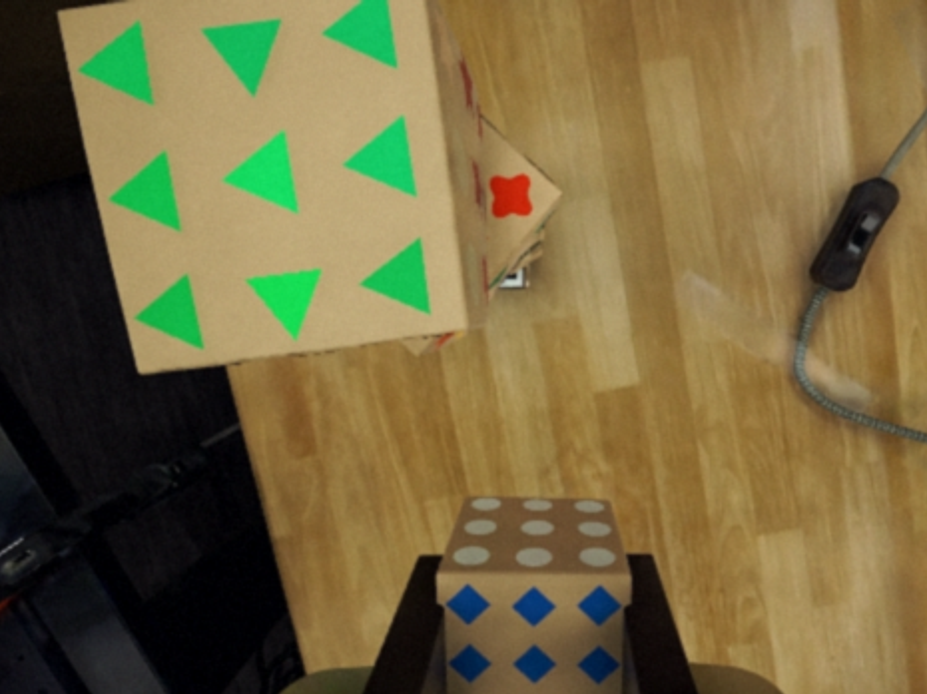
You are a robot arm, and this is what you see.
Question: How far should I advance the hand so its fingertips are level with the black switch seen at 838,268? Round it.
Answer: 0.20 meters.

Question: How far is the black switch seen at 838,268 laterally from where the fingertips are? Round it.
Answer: Right by 0.16 meters.

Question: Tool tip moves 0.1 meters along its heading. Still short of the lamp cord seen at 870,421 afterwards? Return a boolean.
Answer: True

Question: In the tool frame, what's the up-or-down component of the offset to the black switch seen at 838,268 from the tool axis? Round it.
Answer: Up by 0.06 meters.

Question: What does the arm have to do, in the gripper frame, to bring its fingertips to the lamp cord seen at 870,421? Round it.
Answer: Right by 0.18 meters, then down by 0.02 meters, then forward by 0.20 meters.

